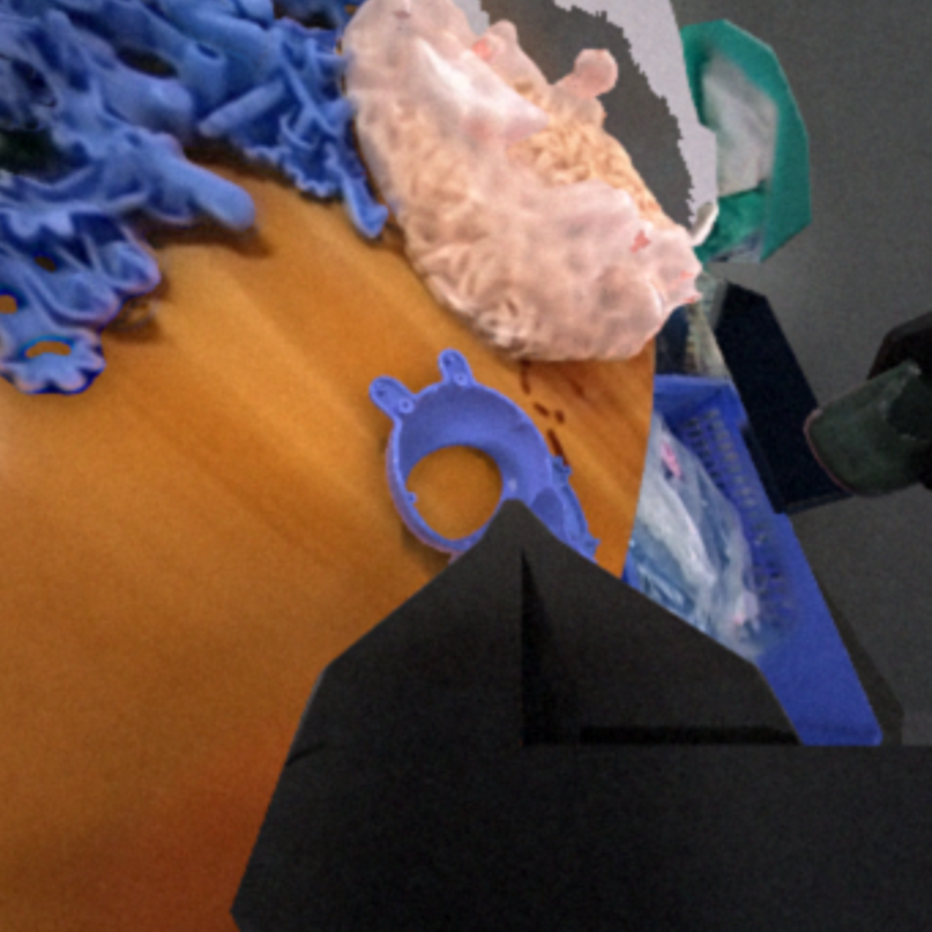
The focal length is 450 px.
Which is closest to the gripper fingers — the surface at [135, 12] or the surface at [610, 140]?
The surface at [135, 12]

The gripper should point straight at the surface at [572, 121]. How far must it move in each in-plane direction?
Right 4.3 centimeters, up 12.2 centimeters

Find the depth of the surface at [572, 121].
About 27.4 centimeters

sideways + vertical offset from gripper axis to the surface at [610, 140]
Right 7.1 centimeters, up 11.5 centimeters

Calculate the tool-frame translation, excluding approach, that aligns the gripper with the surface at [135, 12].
Left 12.2 centimeters, up 13.1 centimeters

